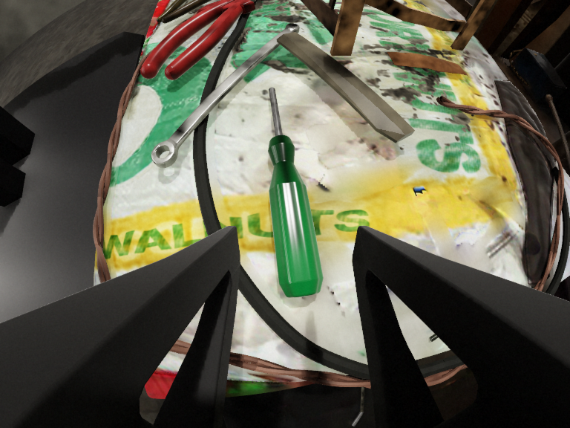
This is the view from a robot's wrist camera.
What's the straight-line gap from fingertip to the brown twisted wire at 123,105 (cm)? No need to be exact. Answer in a sentence.

I'd put it at 21 centimetres.

To aim at the olive handled pliers at 170,15, where should the TCP go, across and up or down (cm)? No need to be exact. Tell me briefly.

Just 14 centimetres to the left and 14 centimetres up.

Report fingertip-to-silver spanner range. Report lengths in cm. No need to be exact. Answer in a sentence.

I estimate 13 centimetres.

you're the gripper. is the grey flat file less than 10 centimetres from your fingertips? Answer yes or no.

No.

Tell me if the red handled pliers at 151,65 is further right than the fingers. Answer yes or no.

No.

What forward distance along the approach axis separates the fingertips from the point at 255,165 (cm)? No need to be exact. Tell me briefly.

10 centimetres or so.

Needed: the hand-frame displacement taking the fingertips to the point at 217,91. Report lengths in cm. No need to be exact. Reply in plain English.

Roughly 6 centimetres to the left, 4 centimetres up and 13 centimetres forward.

